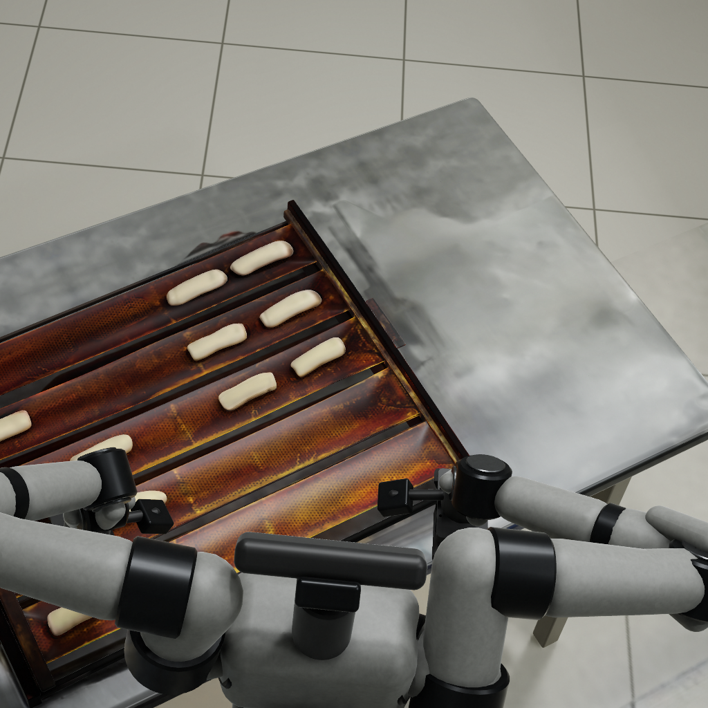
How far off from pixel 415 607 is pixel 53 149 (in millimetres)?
2414

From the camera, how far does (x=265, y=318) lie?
214.7 centimetres

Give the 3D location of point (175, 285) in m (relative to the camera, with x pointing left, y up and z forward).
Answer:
(0.279, 0.108, 2.194)

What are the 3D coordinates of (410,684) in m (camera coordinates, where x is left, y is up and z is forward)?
(-0.057, -0.335, 1.423)

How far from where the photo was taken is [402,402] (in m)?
2.072

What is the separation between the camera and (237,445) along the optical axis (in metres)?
2.032

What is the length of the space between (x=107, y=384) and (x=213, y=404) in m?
0.164

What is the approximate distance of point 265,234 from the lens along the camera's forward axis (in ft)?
7.437

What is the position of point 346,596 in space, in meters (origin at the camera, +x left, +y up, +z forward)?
(0.007, -0.223, 1.289)

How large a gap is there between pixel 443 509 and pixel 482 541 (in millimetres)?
405

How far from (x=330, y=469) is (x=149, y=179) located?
1715mm

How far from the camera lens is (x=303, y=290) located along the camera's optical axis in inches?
86.29

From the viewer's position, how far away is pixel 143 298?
2179mm

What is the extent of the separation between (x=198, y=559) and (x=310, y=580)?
114 millimetres

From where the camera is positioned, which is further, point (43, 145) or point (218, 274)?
point (43, 145)

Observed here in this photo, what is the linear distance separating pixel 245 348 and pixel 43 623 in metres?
0.517

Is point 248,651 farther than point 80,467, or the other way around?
point 80,467

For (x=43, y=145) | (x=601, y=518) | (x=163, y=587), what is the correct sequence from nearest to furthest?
(x=163, y=587), (x=601, y=518), (x=43, y=145)

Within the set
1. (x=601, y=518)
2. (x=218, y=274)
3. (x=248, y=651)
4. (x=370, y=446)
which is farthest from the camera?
(x=218, y=274)

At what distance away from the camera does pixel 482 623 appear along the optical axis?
1383 millimetres

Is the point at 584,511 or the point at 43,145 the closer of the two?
the point at 584,511

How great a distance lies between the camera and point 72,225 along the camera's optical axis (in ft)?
11.235

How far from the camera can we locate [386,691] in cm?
140.7
